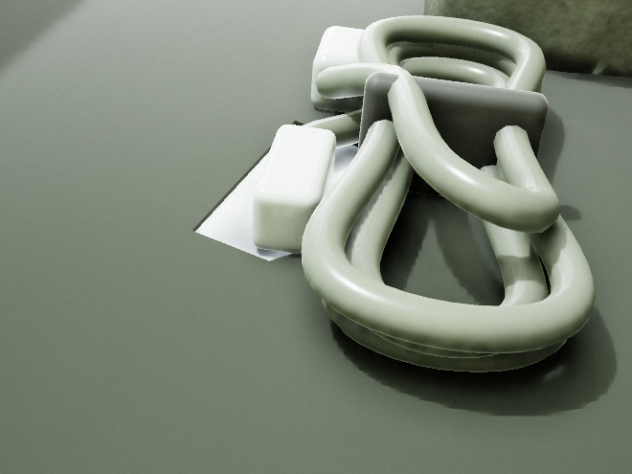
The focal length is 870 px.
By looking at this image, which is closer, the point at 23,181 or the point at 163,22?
the point at 23,181

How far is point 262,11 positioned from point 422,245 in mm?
114

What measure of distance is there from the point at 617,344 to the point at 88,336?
0.079m

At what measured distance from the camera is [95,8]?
0.759ft

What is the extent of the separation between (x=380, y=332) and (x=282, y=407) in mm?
16

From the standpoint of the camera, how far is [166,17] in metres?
0.230

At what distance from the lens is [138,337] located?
12.6 cm

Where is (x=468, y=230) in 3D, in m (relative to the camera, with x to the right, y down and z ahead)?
(0.028, -0.001, 0.155)

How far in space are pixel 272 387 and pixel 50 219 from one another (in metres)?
0.054

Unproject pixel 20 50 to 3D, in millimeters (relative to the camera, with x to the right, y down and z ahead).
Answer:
(-68, -43, 205)

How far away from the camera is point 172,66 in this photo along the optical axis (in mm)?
205

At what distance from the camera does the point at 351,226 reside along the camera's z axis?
0.436ft

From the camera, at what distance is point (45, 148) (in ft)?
0.553

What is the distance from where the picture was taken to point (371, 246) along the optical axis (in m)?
0.131

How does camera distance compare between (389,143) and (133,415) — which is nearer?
(133,415)

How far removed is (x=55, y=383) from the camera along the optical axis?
0.384 feet

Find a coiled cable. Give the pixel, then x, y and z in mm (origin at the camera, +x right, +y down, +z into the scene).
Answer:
(454,121), at (25, -21, 154)

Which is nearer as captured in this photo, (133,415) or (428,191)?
(133,415)
